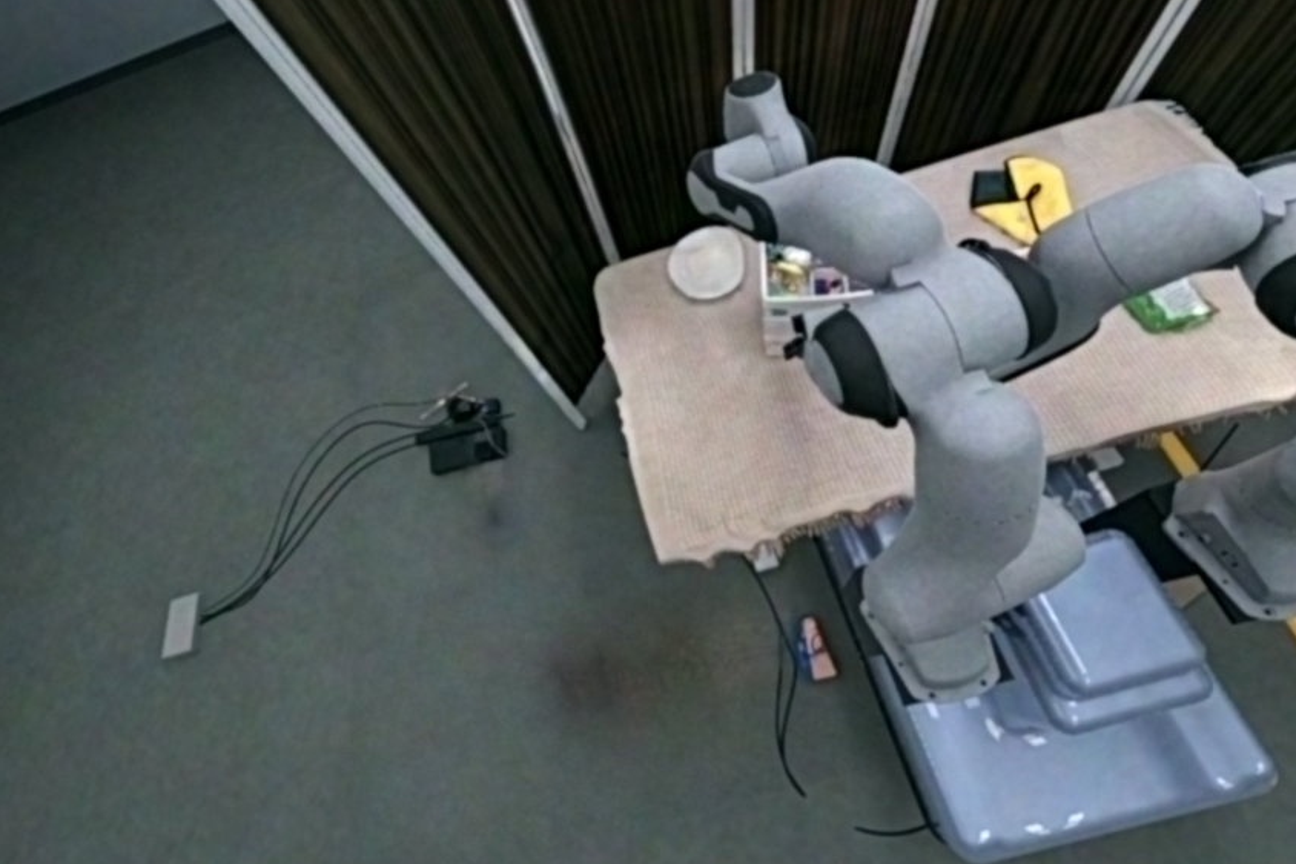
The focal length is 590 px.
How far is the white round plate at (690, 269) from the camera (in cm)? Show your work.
Actual size: about 17.8 cm
Edges: (668, 263), (742, 263)
Size in the image = 742 - 668 = 74 px
Depth = focal length * actual size / size in the image = 590 * 17.8 / 74 = 141.9 cm
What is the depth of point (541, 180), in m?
1.416
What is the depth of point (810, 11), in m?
1.410
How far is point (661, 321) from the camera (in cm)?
136.2
